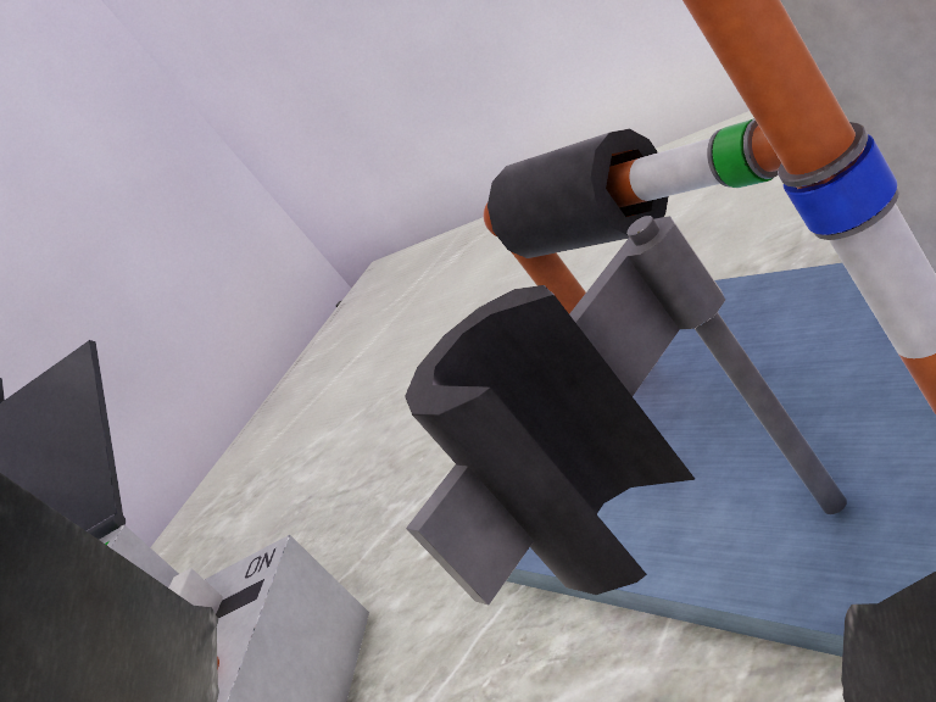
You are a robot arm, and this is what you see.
Query: Quick check: fingertips to the green band seen at (728,152), along the approach axis, how far? Roughly is fine. Don't use digits.
Result: Twenty-five centimetres.
Query: How far ahead of the fingertips, in the direction they point, is the blue band seen at (863,184)? Roughly is fine. Don't use digits.
Result: Thirteen centimetres.
Query: Check whether the end effector's approach axis comes within 4 centimetres of the blue band seen at (863,184).
Result: Nope.
Query: How far to the side of the end effector does the green band seen at (728,152) lie? Roughly is fine. Don't use digits.
Result: Right eight centimetres.
Query: distance from fingertips to pixel (50,494)? Roughly is fine. Don't use digits.
Result: Forty-four centimetres.
Query: Euclidean distance, fingertips → pixel (373,611)? Roughly is fine. Don't use digits.
Result: Thirty-eight centimetres.
Query: How far off are the gripper fingertips from pixel (255,701)? Roughly is fine. Don't use digits.
Result: Thirty-one centimetres.
